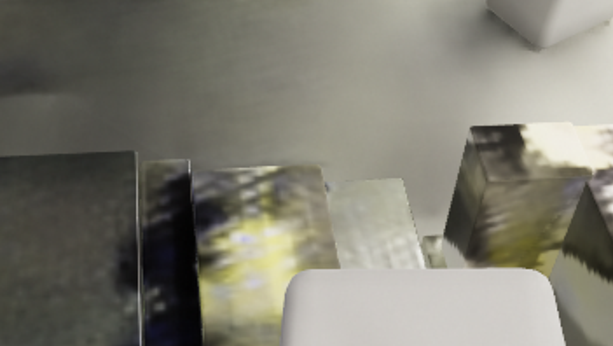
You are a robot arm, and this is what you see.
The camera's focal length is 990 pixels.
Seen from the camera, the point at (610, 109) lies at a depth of thirty-three centimetres.
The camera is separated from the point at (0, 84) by thirty-two centimetres.
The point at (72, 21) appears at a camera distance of thirty-five centimetres.
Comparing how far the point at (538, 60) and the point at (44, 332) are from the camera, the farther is the point at (538, 60).
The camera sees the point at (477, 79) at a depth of thirty-four centimetres.
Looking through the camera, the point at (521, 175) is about twenty-three centimetres away.
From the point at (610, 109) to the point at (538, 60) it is three centimetres.
